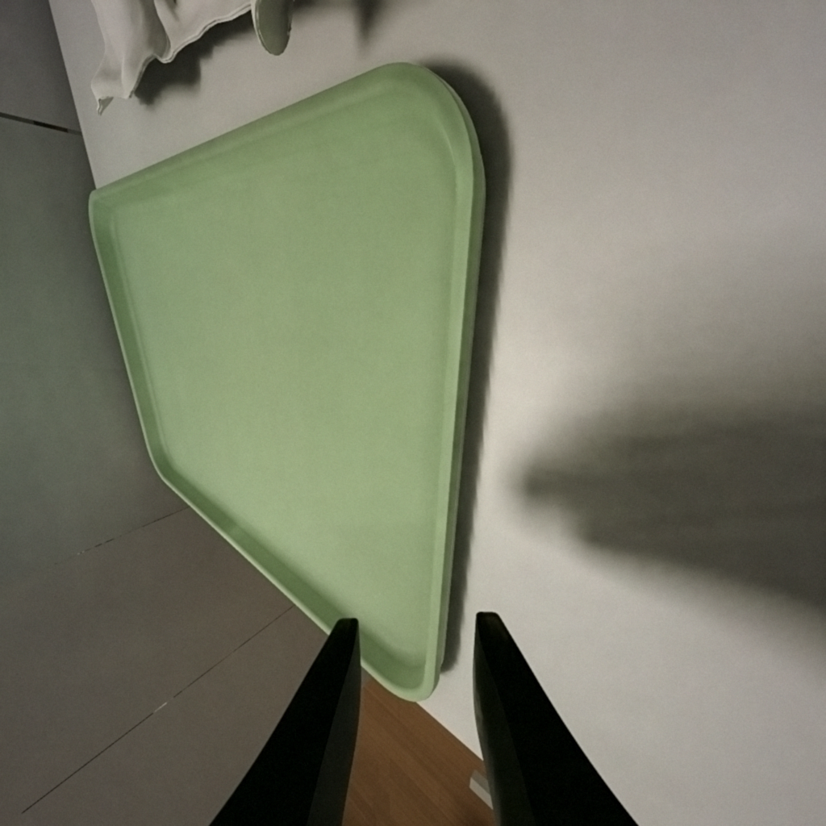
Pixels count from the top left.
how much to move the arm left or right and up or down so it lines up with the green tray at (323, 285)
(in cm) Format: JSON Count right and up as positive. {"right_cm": -4.1, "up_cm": 9.1}
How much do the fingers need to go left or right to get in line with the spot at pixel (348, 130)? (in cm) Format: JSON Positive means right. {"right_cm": -2.3}
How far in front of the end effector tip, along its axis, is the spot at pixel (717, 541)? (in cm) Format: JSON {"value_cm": 0.7}
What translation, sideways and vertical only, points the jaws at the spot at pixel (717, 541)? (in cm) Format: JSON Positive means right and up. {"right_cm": 7.8, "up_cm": 2.3}
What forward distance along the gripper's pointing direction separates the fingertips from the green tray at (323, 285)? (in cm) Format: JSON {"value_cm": 9.5}
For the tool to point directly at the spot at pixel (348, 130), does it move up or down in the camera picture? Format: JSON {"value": "up"}
